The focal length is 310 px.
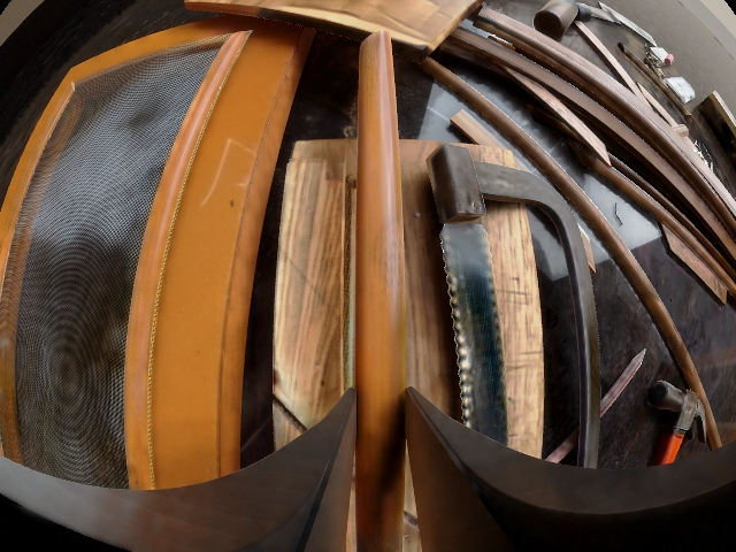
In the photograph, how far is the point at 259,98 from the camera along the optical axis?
0.619 ft

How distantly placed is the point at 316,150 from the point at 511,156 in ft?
0.406

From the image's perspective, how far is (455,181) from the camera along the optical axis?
0.141 metres

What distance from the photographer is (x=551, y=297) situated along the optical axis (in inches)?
7.69

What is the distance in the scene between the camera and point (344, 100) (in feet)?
0.746

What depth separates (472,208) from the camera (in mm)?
141

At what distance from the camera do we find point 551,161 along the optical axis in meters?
0.211

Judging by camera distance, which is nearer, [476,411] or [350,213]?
[476,411]

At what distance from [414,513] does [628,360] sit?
205mm

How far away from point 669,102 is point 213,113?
599mm

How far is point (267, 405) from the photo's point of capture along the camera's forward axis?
179 millimetres

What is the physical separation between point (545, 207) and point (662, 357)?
0.195 m

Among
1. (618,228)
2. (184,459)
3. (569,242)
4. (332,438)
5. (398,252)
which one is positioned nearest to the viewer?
(332,438)

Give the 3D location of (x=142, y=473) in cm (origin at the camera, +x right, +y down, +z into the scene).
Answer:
(-13.9, 12.2, 12.8)

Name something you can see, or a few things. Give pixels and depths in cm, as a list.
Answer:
- long brown wooden strip [378, 150]: 12.7 cm
- long wooden rod [603, 225]: 20.1 cm
- grey hacksaw [462, 197]: 14.0 cm
- thin wooden strip [637, 91]: 24.4 cm

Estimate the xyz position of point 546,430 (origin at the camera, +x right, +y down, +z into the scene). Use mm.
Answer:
(126, 109, 175)

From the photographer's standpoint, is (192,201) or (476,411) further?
(192,201)

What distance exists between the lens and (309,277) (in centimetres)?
15.1
